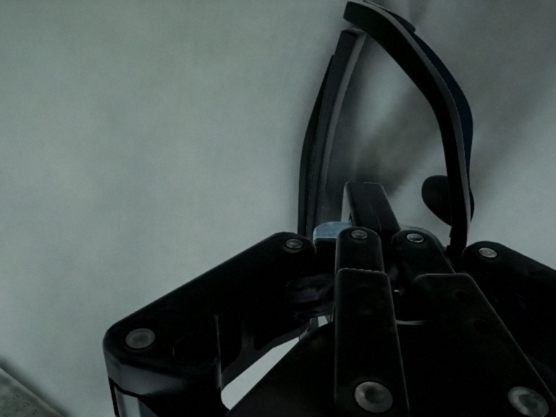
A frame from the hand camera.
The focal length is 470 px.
Operator: Estimate, in the real 3D scene, the distance from point [69, 293] to the black sunglasses @ [430, 82].
(a) 683 millimetres (b) 1374 millimetres (c) 169 millimetres (d) 339 millimetres
Robot: c
Operator: Which one is closer up, the black sunglasses @ [430, 82] or point [69, 293]?
(a) point [69, 293] (b) the black sunglasses @ [430, 82]
Robot: b
Operator: Farther one, point [360, 56] or point [411, 222]?
(a) point [360, 56] (b) point [411, 222]
Robot: b
Operator: Point [498, 163]: more than 300 millimetres from the lens or not?
(a) No (b) Yes
Robot: a
Operator: Range to point [381, 372]?
(a) 177 millimetres (b) 81 millimetres (c) 37 millimetres (d) 387 millimetres
Robot: b
Operator: At what distance from the camera does point [321, 32] appear?
(a) 259 millimetres (b) 443 millimetres (c) 757 millimetres (d) 152 millimetres
Robot: d
